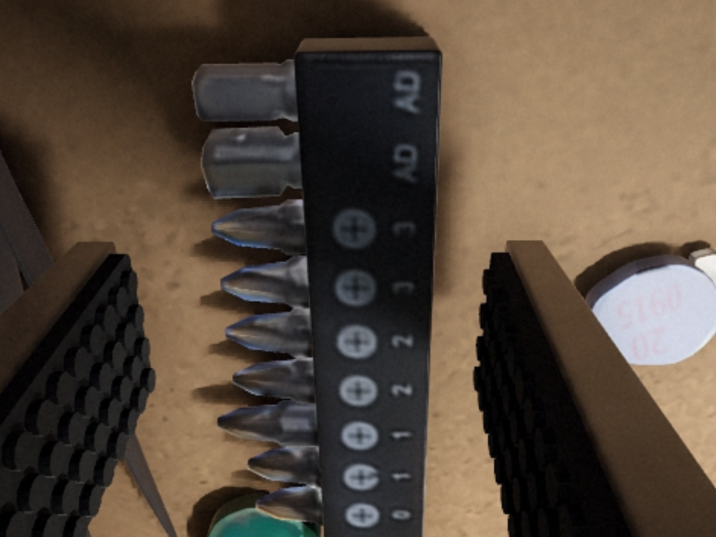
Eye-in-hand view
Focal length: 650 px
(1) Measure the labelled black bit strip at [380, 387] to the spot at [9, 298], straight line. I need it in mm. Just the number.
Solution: 55
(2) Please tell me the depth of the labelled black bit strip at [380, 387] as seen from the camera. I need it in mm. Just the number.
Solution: 93
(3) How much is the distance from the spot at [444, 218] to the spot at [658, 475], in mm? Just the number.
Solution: 52
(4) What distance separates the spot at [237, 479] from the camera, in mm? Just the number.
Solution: 116
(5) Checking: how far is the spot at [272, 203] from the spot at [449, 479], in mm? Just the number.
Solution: 60
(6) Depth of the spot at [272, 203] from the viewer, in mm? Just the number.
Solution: 91
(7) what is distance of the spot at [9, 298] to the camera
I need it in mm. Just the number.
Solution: 94
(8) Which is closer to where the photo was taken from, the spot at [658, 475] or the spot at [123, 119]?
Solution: spot at [658, 475]
